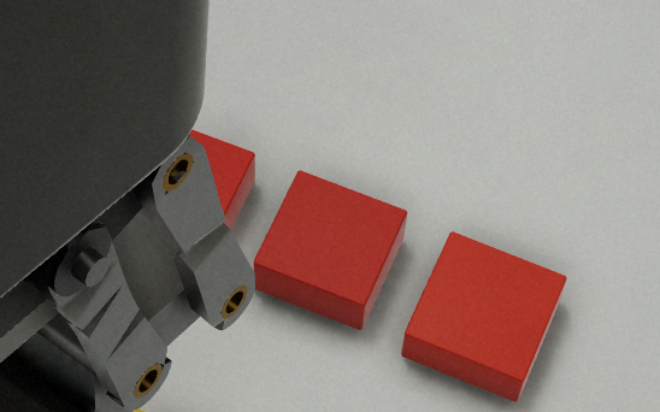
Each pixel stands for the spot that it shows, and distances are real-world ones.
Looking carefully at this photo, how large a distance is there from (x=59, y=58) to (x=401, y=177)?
27.6cm

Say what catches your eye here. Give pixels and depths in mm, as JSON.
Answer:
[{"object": "small red block", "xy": [316, 230], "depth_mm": 462}]

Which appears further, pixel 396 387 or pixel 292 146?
pixel 292 146

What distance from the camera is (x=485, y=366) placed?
449mm

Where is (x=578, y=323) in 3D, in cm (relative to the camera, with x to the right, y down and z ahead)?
(5.9, 2.8, 46.9)

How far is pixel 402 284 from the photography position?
1.548ft

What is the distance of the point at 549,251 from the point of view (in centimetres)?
47.8

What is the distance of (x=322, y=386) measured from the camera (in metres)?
0.46

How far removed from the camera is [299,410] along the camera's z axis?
1.494 ft

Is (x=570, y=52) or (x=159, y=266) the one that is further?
(x=570, y=52)

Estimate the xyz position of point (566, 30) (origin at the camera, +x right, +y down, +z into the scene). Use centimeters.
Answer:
(6.1, -4.5, 50.9)

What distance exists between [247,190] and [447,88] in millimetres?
59

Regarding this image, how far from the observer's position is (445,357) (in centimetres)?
45.3

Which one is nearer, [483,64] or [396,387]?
[396,387]

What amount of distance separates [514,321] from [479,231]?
33mm

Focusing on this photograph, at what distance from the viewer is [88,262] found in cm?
25.0

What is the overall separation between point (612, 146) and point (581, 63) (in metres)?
0.03

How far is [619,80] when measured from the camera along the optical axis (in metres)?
0.50
